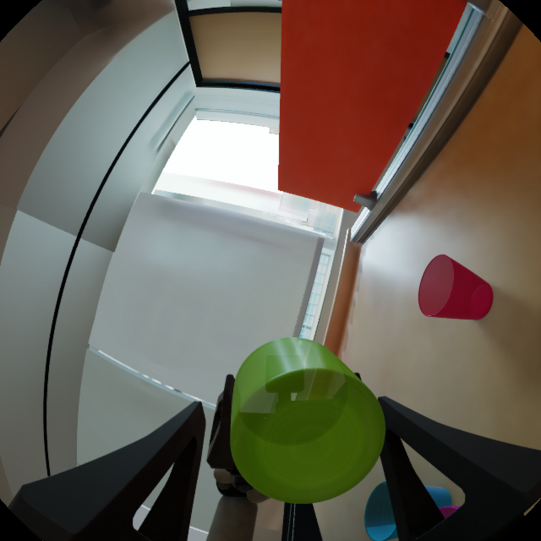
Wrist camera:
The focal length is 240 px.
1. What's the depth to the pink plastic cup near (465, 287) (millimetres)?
Estimated at 208 millimetres.
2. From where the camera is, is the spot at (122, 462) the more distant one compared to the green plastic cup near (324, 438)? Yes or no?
No.
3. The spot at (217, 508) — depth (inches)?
About 8.0 inches from the camera.
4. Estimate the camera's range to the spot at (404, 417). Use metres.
I'd estimate 0.063 metres.
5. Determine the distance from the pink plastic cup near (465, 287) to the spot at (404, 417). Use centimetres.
Just about 22.4 centimetres.
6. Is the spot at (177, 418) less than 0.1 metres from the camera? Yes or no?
Yes.
